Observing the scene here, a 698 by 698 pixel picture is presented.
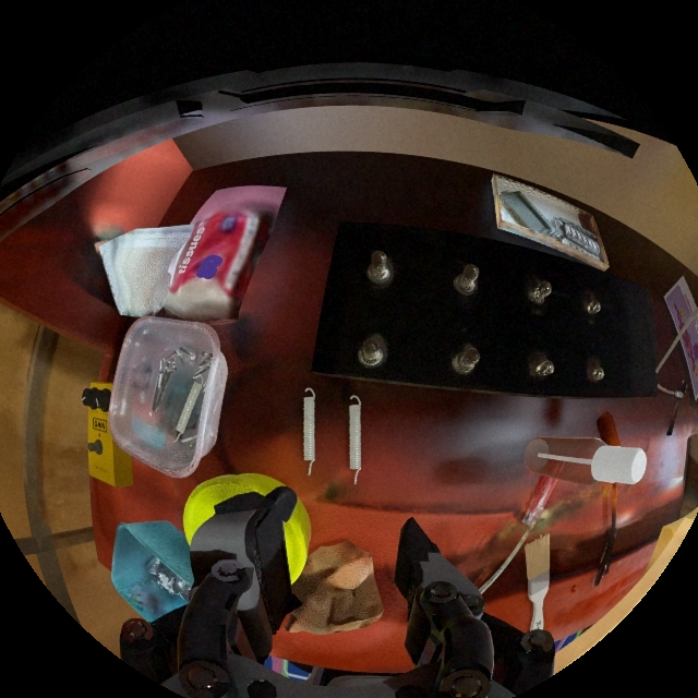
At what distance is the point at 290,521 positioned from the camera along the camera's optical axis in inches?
5.51

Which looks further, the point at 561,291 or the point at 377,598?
the point at 561,291

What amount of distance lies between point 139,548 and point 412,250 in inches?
14.65

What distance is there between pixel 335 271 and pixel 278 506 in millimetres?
164

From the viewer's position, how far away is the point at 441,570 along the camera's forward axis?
0.201ft

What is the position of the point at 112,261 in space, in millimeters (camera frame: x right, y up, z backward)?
(-258, 96, -198)

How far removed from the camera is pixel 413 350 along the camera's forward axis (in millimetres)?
180

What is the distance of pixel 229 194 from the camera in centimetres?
23.5

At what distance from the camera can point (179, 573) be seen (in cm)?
11.7

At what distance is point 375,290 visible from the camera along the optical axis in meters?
0.189

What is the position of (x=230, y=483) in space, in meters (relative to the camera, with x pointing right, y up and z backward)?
(-0.078, -0.089, -0.148)

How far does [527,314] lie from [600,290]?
0.104 m

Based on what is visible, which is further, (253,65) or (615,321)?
(615,321)

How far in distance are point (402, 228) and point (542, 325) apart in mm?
137

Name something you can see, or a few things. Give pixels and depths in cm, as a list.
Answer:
- clear tub (151, 440): 18.6 cm
- long black box (505, 293): 17.9 cm
- orange handled screwdriver (616, 483): 14.1 cm

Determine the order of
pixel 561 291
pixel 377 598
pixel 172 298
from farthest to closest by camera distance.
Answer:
pixel 172 298 → pixel 561 291 → pixel 377 598

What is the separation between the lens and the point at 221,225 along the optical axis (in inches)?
7.47

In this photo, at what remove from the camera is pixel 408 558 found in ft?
0.229
